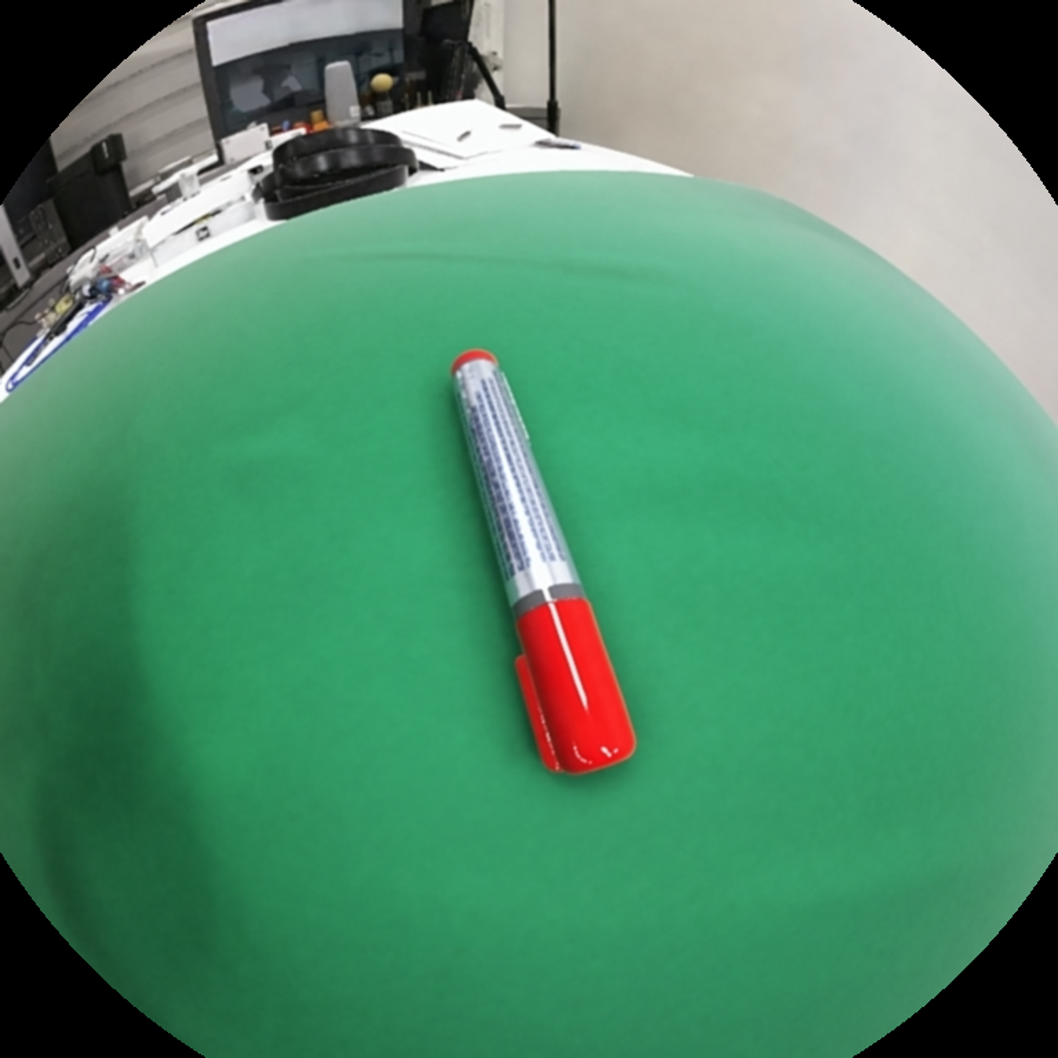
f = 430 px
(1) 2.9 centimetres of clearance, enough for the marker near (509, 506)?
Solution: Yes
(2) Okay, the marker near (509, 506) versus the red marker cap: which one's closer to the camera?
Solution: The red marker cap is closest.
